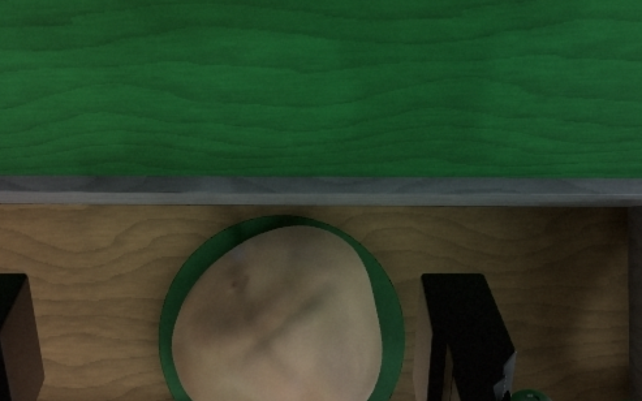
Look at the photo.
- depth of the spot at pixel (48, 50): 15.2cm.
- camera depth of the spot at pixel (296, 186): 19.1cm.
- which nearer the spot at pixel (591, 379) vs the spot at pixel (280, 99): The spot at pixel (280, 99).
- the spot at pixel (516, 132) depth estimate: 17.6cm.
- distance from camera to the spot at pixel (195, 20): 14.6cm.
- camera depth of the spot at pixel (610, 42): 15.2cm.
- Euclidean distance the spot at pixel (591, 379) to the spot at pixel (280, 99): 14.7cm.
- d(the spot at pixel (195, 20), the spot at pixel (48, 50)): 2.8cm.
